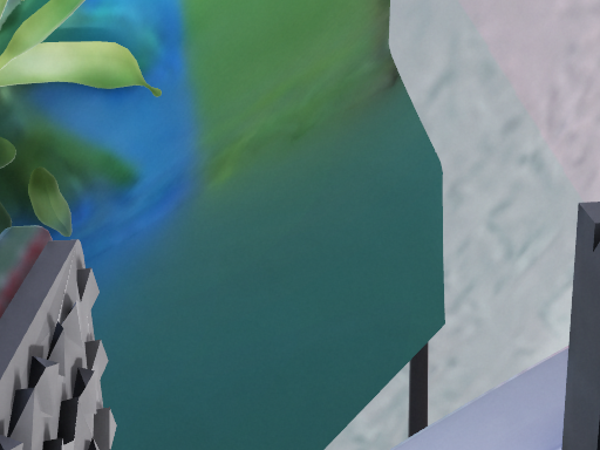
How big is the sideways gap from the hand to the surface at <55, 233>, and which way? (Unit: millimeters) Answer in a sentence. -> To line the gripper up with the surface at <55, 233>, it needs to move 65mm to the left.
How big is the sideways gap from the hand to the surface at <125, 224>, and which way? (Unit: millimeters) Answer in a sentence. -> To line the gripper up with the surface at <125, 224>, it needs to move 48mm to the left.
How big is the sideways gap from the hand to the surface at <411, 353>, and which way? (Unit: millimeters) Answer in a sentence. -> To line the gripper up with the surface at <411, 353>, it needs to move 41mm to the right.
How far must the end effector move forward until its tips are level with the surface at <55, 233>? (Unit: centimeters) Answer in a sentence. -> Ignoring sideways offset, the surface at <55, 233> is ahead of the fingertips along the gripper's axis by 17.7cm.
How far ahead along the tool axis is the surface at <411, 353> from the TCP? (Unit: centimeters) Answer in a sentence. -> Depth-wise, along the approach, the surface at <411, 353> lies in front of the fingers by 26.7cm.
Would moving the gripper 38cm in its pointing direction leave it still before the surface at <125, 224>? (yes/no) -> no
